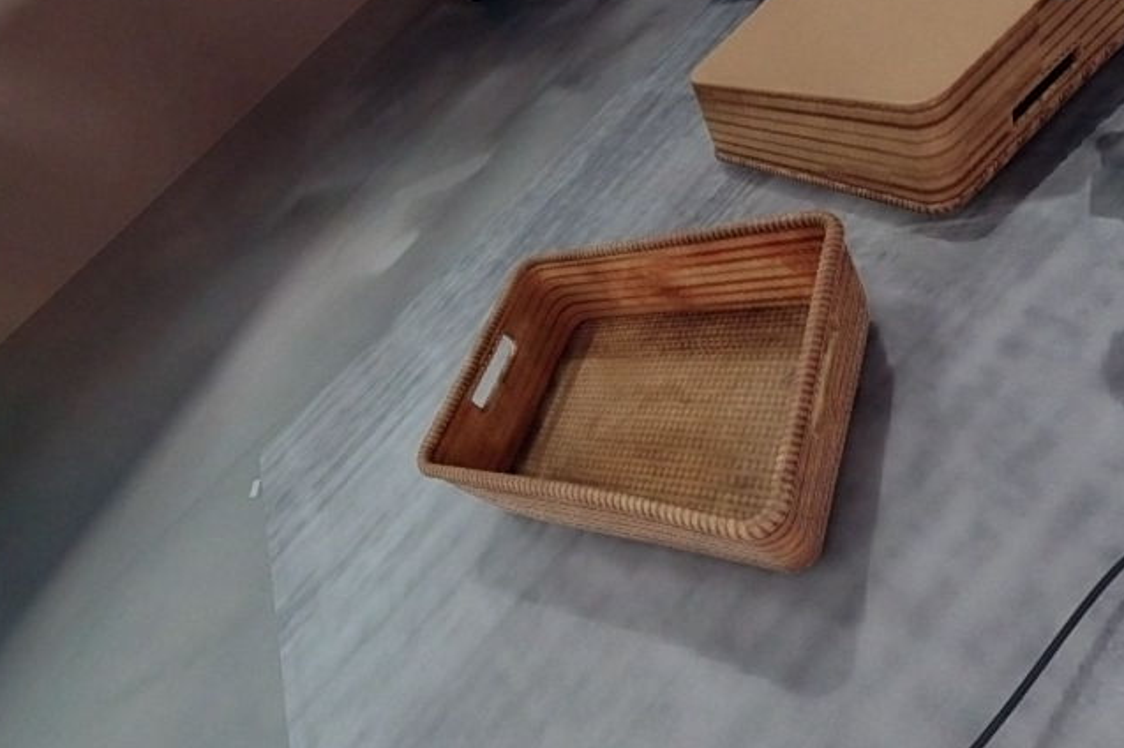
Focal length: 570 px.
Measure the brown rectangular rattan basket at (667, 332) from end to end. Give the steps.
True span ≈ 30.0 cm
Edge pixels: (612, 536), (676, 233)
Span in the image = √((676 - 612)² + (536 - 233)²) = 310 px
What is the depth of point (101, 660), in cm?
98.0
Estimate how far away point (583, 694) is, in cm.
49.1
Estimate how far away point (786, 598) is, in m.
0.448
